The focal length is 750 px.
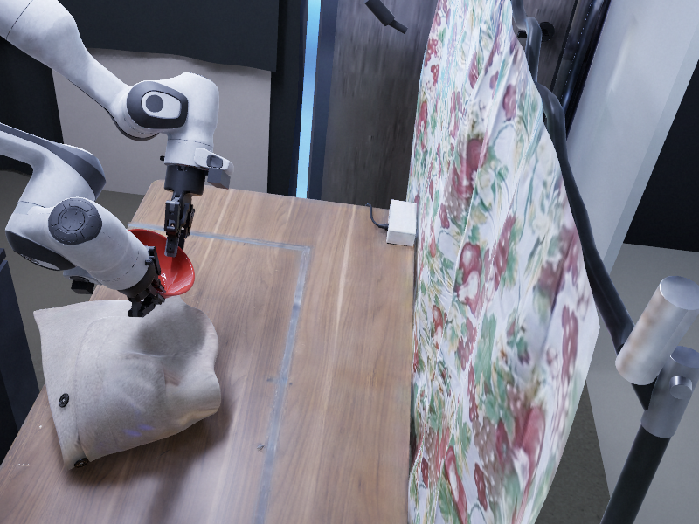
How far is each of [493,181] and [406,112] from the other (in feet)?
7.616

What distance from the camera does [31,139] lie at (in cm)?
107.2

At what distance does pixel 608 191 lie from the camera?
258.0cm

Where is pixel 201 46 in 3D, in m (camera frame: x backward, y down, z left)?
(-2.946, -0.853, 0.586)

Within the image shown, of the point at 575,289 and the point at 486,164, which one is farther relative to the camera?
the point at 486,164

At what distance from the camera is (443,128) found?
1572 mm

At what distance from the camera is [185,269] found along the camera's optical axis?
4.665 ft

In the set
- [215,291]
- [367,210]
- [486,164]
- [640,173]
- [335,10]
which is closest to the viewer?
[486,164]

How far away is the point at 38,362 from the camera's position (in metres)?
2.657

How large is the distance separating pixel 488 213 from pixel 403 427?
0.697 m

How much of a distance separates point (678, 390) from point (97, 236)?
0.801 m

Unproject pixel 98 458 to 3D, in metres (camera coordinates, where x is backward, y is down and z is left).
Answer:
(-1.382, 0.362, 0.462)

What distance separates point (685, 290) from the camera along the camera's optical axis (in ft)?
1.304

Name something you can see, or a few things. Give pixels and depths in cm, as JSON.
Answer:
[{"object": "white power socket box", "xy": [397, 220], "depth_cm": 196.1}, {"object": "beige cloth", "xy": [145, 383], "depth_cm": 134.2}]

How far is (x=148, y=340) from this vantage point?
144.2 cm

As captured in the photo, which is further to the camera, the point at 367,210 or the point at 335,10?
the point at 335,10

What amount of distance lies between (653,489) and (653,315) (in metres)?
2.376

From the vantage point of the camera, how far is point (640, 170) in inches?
91.50
